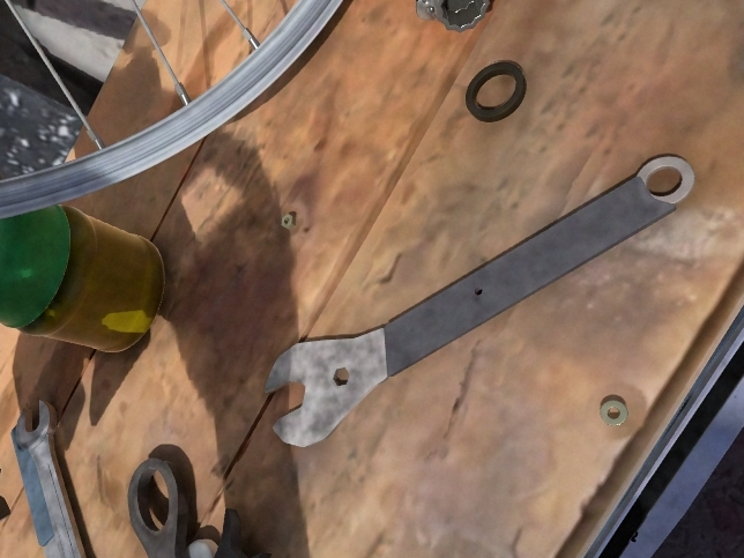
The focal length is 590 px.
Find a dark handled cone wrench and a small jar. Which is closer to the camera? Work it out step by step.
Dark handled cone wrench: pixel (387, 361), depth ~ 25.8 cm
Small jar: pixel (116, 306), depth ~ 32.8 cm
Compare the depths: 25.8 < 32.8
Answer: dark handled cone wrench
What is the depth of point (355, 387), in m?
0.265
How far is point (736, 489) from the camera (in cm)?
96.7
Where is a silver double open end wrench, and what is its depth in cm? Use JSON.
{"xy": [52, 485], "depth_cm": 36.0}
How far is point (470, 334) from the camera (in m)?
0.244
